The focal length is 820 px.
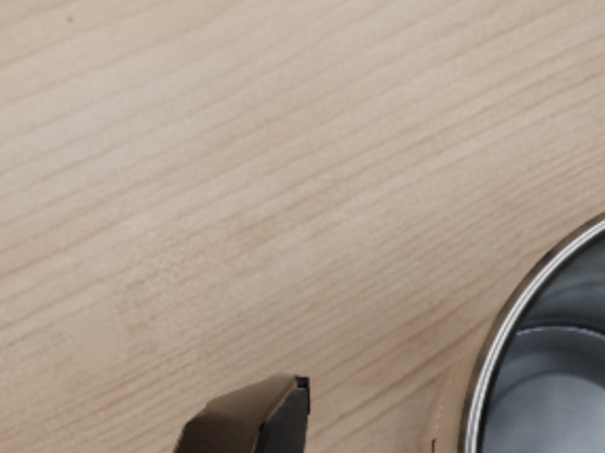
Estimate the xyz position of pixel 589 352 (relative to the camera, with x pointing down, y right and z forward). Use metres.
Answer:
(0.029, 0.066, 0.181)

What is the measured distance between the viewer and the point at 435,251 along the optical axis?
188 millimetres

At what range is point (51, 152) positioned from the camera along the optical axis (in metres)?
0.194

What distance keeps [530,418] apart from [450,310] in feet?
0.099

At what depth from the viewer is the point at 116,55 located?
20.0 centimetres

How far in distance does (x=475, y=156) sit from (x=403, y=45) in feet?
0.107

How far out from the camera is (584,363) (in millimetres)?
180

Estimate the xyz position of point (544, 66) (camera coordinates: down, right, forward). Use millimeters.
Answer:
(-39, 59, 200)

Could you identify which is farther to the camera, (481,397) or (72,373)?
(72,373)

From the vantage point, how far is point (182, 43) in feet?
0.659

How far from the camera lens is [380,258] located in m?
0.188

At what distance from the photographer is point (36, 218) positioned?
190 millimetres

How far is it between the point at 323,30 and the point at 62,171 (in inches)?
2.74

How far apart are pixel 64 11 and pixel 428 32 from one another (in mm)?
87

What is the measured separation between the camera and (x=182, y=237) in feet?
0.620

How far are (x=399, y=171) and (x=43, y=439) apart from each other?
0.099 m

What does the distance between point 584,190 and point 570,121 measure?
0.018m

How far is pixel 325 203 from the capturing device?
0.627 ft

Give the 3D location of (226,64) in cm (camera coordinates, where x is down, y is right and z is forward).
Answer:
(-3.8, -1.8, 20.0)
